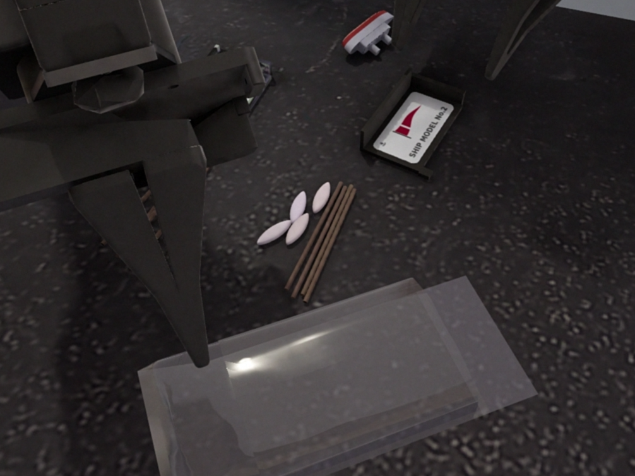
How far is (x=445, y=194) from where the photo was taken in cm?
33.0

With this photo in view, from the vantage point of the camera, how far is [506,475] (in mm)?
245

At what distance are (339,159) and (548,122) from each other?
12.0 centimetres

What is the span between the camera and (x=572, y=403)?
0.262 metres

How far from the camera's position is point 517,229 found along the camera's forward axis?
1.035 feet

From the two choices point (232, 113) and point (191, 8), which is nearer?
point (232, 113)

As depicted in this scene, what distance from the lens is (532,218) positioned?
0.320 m

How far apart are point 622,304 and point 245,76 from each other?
0.194 m

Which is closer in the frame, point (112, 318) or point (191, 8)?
point (112, 318)

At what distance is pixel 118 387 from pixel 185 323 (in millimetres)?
63

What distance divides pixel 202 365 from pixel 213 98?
102 mm

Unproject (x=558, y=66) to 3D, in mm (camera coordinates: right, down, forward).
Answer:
(145, -103, 389)

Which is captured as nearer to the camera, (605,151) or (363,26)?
(605,151)

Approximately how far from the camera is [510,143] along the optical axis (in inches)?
13.80

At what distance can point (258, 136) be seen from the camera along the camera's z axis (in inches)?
14.01

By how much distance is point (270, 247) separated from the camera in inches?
12.24

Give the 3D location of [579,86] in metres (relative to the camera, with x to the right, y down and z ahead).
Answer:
(0.154, -0.089, 0.378)
